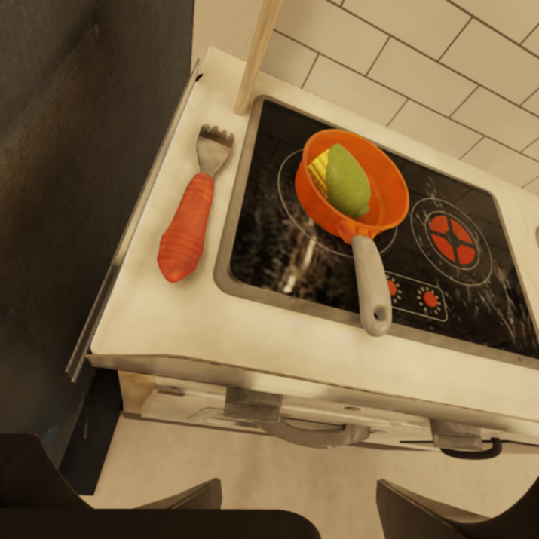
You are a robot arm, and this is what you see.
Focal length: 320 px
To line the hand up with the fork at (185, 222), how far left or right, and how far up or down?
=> Left: 65 mm; up: 100 mm
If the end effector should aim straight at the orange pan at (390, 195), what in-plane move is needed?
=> Right: 75 mm; up: 108 mm
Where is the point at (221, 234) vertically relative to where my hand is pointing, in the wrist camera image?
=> Up: 88 mm
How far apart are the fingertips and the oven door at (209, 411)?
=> Approx. 231 mm
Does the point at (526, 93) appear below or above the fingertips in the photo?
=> Above
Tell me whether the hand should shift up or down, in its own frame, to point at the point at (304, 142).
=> Up
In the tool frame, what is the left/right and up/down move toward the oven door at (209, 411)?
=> Left: 90 mm; down: 116 mm
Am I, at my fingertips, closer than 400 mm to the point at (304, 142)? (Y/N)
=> Y
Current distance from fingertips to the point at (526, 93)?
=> Approx. 369 mm
